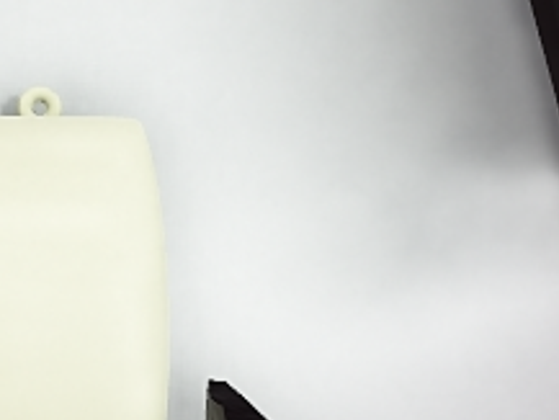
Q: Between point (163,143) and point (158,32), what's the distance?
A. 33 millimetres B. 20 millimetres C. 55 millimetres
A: B
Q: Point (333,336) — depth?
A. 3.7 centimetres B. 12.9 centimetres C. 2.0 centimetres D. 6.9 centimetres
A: B
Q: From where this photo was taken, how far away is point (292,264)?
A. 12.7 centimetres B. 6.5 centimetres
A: A
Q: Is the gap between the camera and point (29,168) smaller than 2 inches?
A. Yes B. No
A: B
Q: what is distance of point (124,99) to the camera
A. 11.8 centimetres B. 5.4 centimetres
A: A
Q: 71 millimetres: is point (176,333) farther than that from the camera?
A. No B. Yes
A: B
